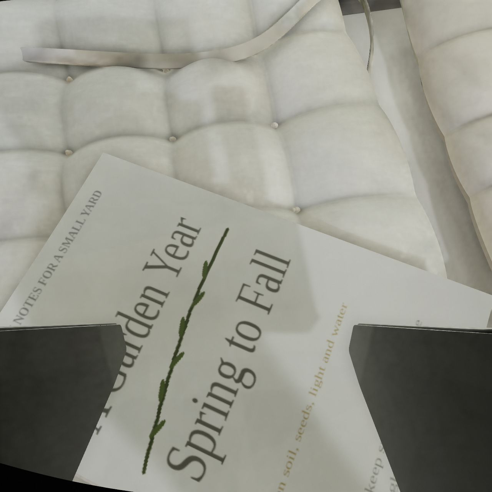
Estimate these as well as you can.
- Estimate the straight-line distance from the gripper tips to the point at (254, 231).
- roughly 69 mm
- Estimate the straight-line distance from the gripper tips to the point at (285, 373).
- roughly 53 mm
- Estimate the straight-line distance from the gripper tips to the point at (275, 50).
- roughly 229 mm
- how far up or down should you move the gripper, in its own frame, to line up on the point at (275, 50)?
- up 69 mm
